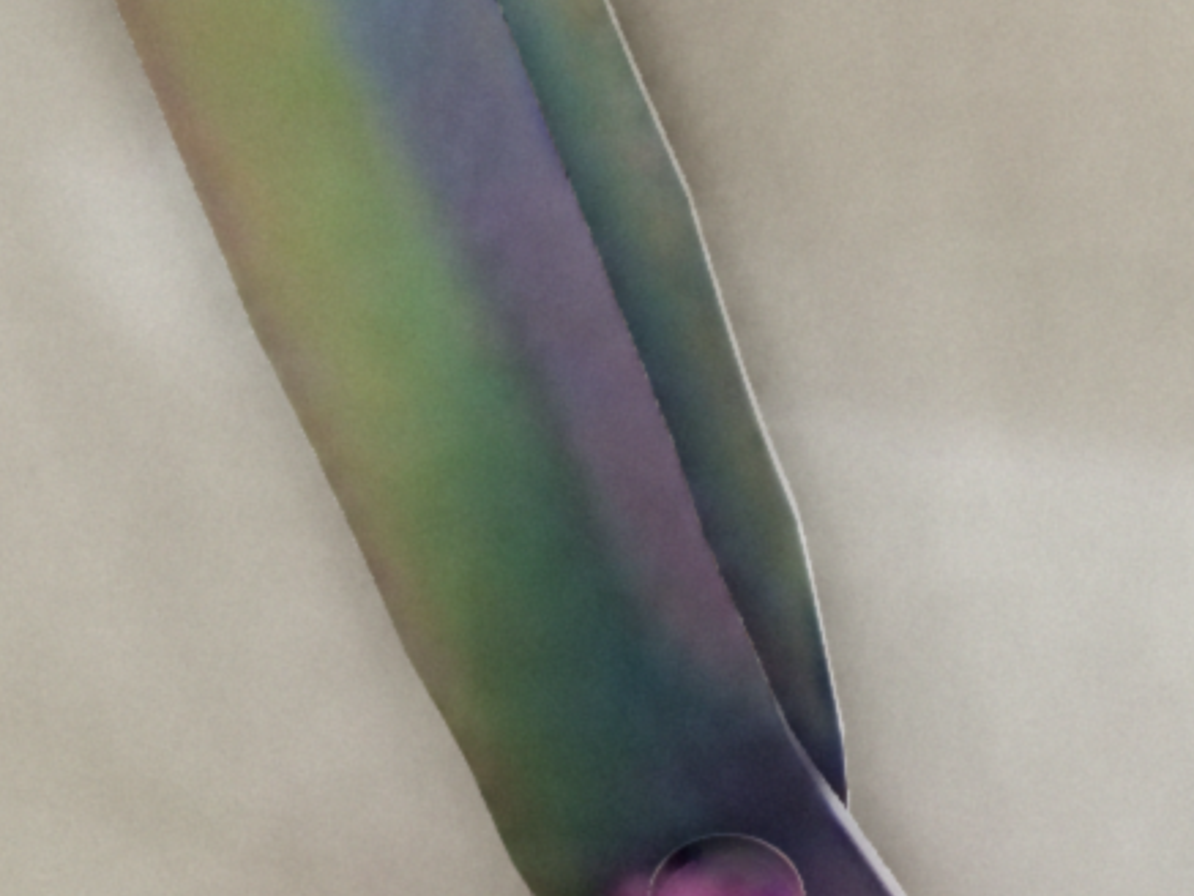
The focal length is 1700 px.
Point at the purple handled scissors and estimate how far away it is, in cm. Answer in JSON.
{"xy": [424, 170], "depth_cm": 7.5}
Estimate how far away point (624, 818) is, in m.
0.085
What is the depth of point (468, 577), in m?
0.081
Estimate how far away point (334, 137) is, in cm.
7.5
